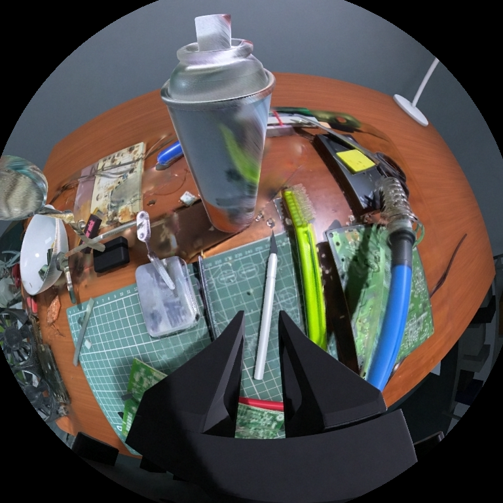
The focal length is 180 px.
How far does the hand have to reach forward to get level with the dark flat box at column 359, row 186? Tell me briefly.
Approx. 121 mm.
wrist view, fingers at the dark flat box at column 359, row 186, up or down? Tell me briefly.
Shift up.
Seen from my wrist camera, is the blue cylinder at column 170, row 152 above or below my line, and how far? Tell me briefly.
Moving 111 mm up aligns it.
